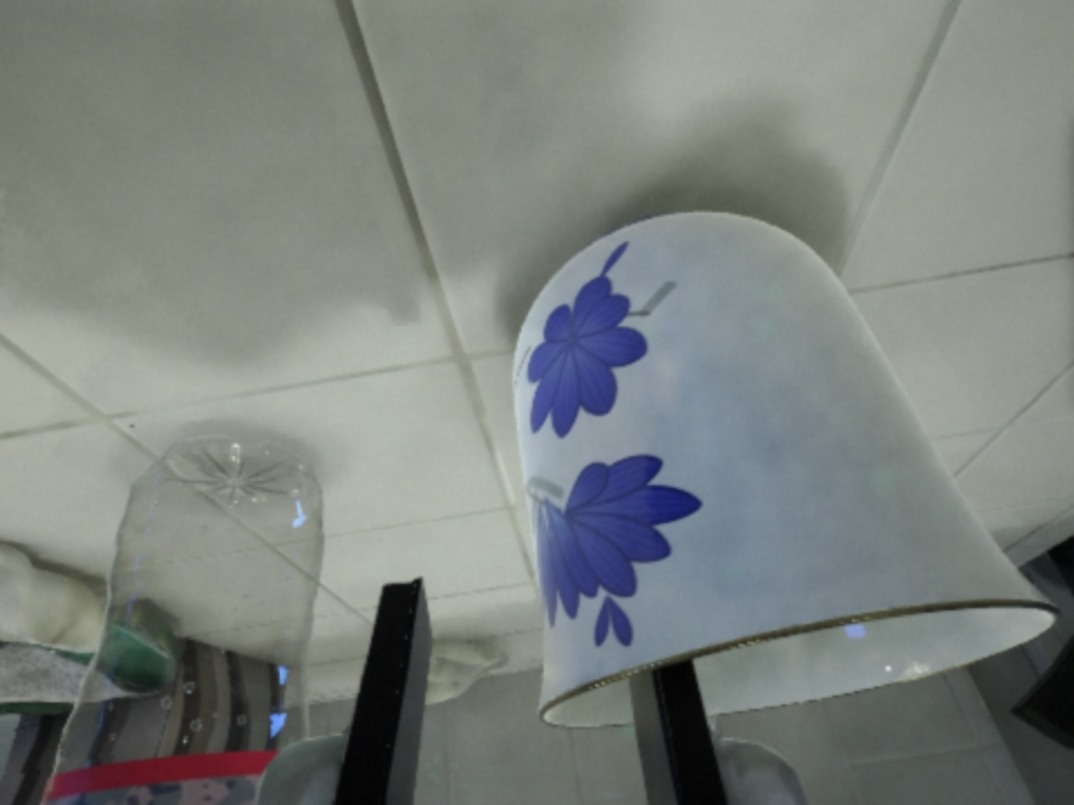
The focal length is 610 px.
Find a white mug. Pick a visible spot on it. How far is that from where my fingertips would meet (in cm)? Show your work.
Where the fingertips would meet: pixel (528, 600), depth: about 11.8 cm
White mug: pixel (683, 374), depth: about 10.7 cm
Forward = object depth - fingertip depth = 10.7 - 11.8 = -1.1 cm
Right of the fingertips: about 2.7 cm
Down from the fingertips: about -4.3 cm
Straight-line distance = sqrt(forward^2 + right^2 + down^2) = sqrt((-1.1)^2 + 2.7^2 + (-4.3)^2) = 5.2 cm
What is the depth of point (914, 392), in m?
0.235
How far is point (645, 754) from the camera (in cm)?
10.2
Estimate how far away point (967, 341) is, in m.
0.211
